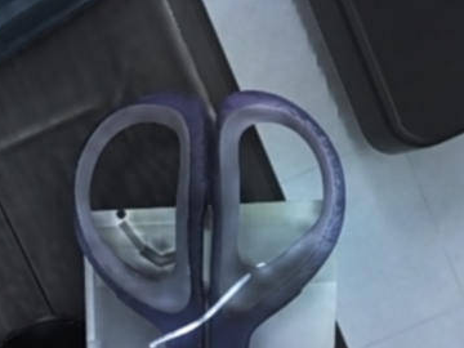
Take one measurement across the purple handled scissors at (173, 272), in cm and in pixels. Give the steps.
True size ≈ 7.3 cm
Edges: (85, 273), (337, 271)
Size in the image = √((337 − 85)² + (273 − 271)²) = 252 px
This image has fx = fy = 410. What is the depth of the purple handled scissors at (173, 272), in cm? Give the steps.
Depth = focal length × true size ÷ size in the image = 410 × 7.3 ÷ 252 = 11.9 cm
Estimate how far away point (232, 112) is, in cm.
10.4
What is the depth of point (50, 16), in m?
0.139
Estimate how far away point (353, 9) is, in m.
0.662
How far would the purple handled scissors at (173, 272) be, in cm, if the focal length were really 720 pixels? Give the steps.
Depth = focal length × true size ÷ size in the image = 720 × 7.3 ÷ 252 = 20.9 cm
